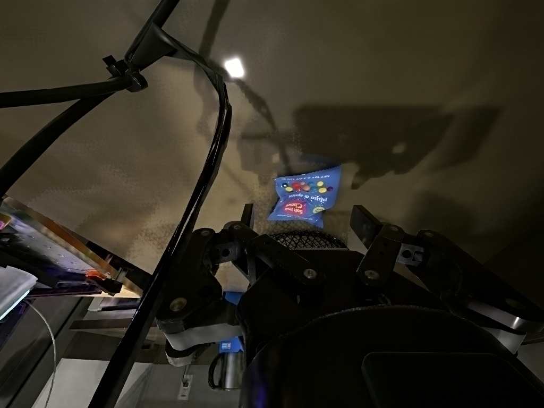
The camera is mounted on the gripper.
Operator: Can you estimate how far the blue snack packet at [305, 193] is from the black wire mesh basket at [285, 235]? A rough figure will do.
Robot: roughly 9 cm
Operator: Can you estimate how far the point at [429, 49] is from the point at [143, 253]? A rough figure will do.
Robot: roughly 41 cm
Operator: Can you estimate how far the point at [195, 357] is from the point at [449, 289]? A rough figure will do.
Robot: roughly 12 cm
Operator: Can you estimate how far the point at [173, 333] is from the point at [88, 181]? A rough figure will do.
Robot: roughly 21 cm
Operator: The black wire mesh basket at [285, 235] is how far from the camera? A rough figure will do.
Robot: roughly 25 cm
